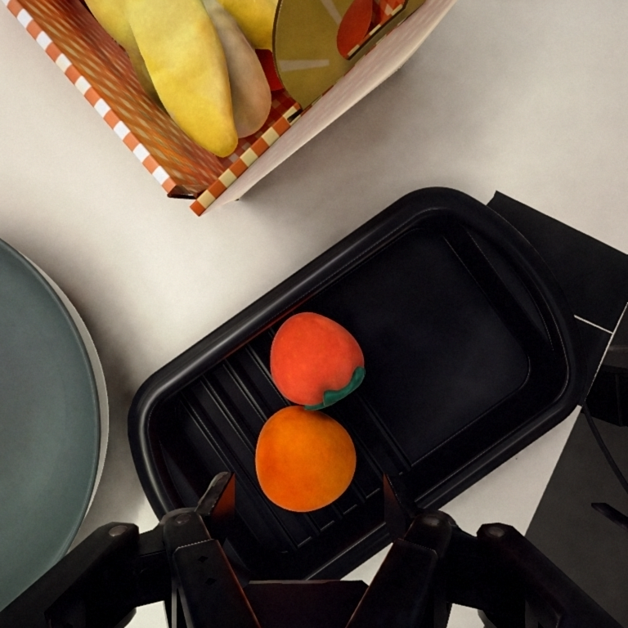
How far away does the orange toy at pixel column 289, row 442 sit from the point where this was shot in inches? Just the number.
7.1
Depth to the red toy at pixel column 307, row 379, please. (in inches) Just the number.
6.7
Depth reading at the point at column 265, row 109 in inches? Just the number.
6.9
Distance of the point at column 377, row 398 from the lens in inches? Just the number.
8.7
